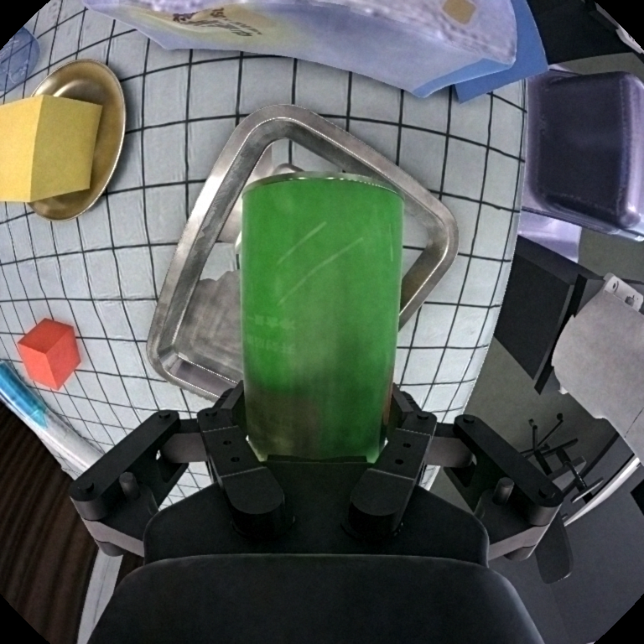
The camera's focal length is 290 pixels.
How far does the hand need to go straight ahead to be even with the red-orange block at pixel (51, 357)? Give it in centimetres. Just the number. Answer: 4.5
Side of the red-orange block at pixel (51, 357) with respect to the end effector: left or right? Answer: left
